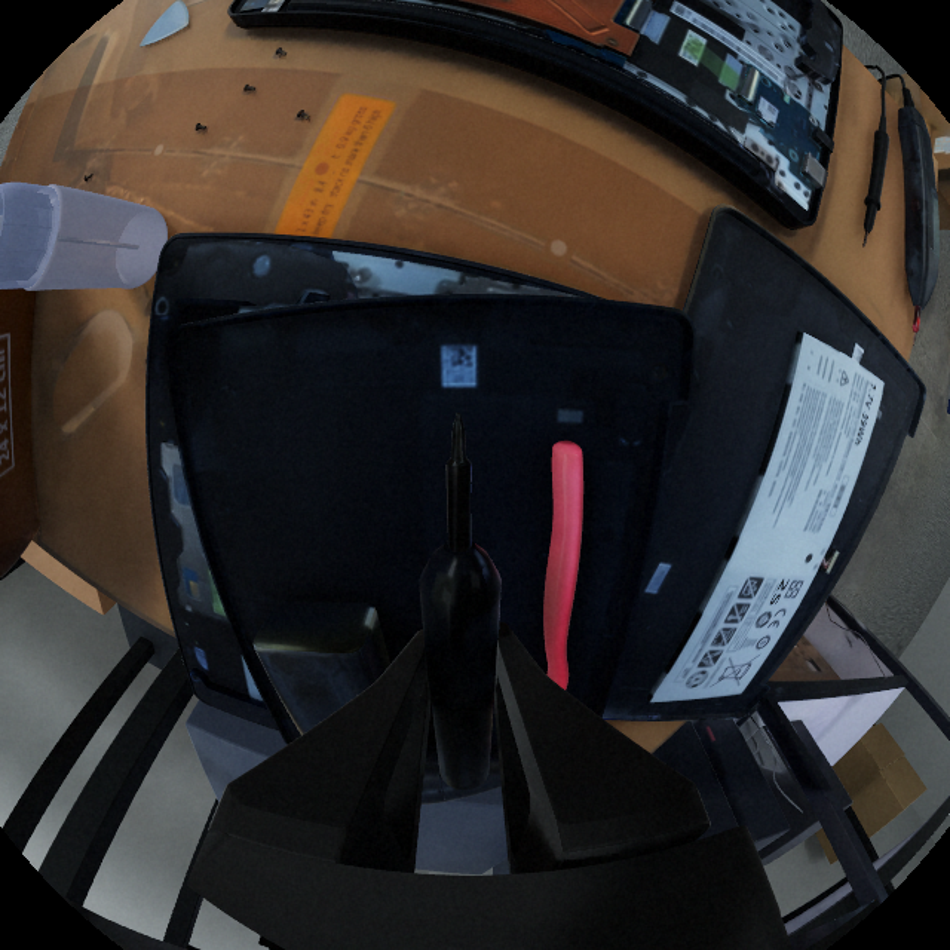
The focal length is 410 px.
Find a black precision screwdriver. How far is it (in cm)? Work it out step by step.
Location: (459, 686)
Edge pixels: (420, 601), (500, 601)
Span in pixels = 500 - 420 = 80 px
Actual span ≈ 1.8 cm
Distance from the camera = focal length × actual span / span in pixels = 410 × 1.8 / 80 = 9.2 cm
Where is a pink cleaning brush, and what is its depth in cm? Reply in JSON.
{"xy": [563, 536], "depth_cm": 14.2}
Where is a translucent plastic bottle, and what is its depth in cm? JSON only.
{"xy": [132, 233], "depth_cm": 10.2}
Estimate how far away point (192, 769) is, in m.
1.053
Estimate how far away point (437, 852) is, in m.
0.359
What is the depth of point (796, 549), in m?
0.177
